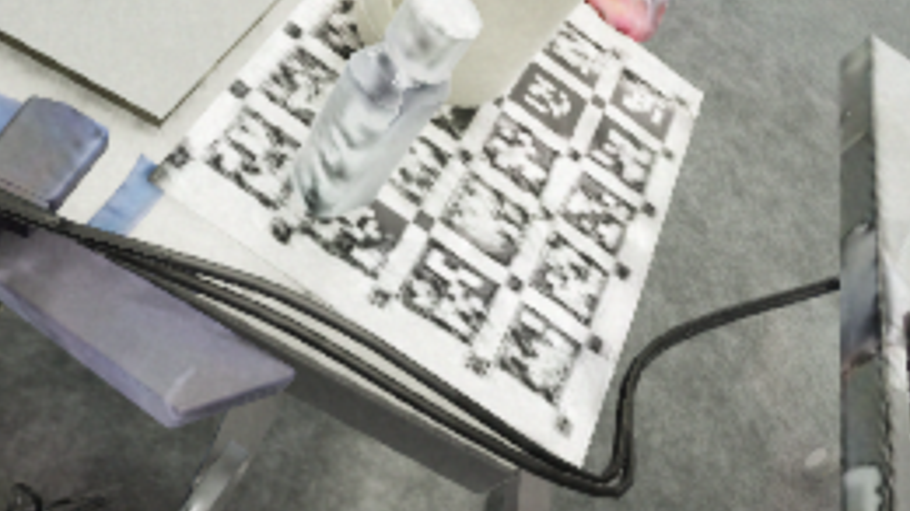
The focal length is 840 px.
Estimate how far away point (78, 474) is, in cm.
99.0
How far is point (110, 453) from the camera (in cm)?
101.5
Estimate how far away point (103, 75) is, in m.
0.321
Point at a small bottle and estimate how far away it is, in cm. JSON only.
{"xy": [362, 103], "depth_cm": 29.2}
